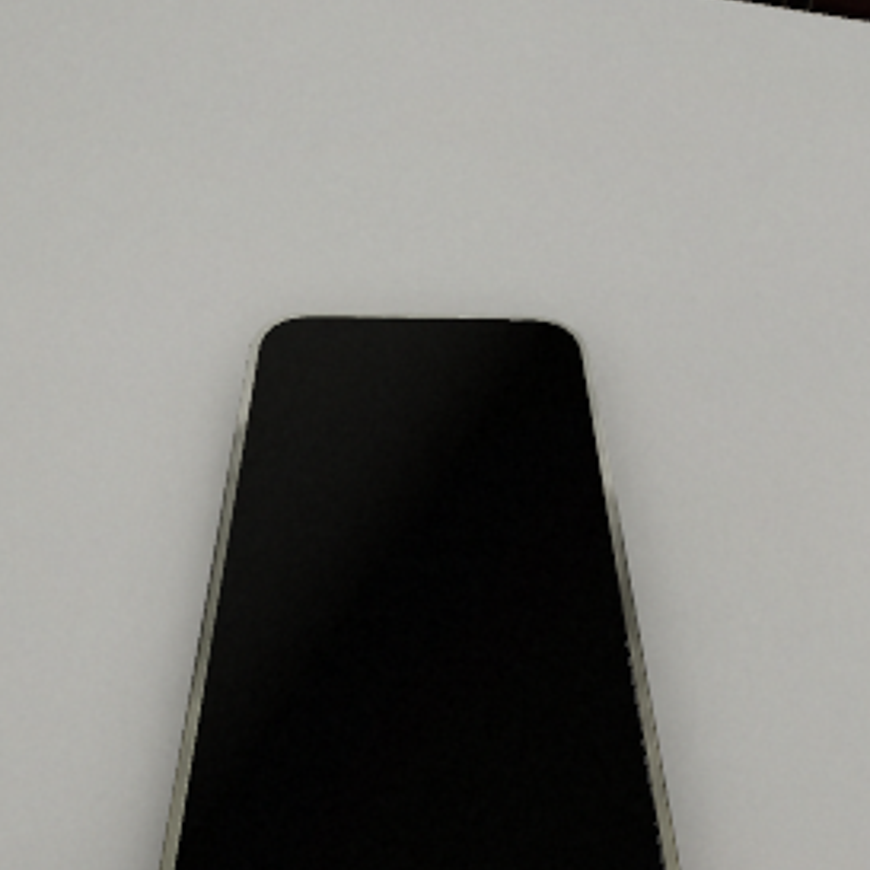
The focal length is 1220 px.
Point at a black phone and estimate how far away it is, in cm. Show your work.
Location: (482, 756)
Opposite edges: (192, 683), (646, 683)
Size in pixels = 646 − 192 = 454 px
Actual size ≈ 7.4 cm
Distance from the camera = focal length × actual size ÷ size in pixels = 1220 × 7.4 ÷ 454 = 19.9 cm
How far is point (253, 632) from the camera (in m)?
0.205
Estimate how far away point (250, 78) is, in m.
0.386
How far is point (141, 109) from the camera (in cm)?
36.9
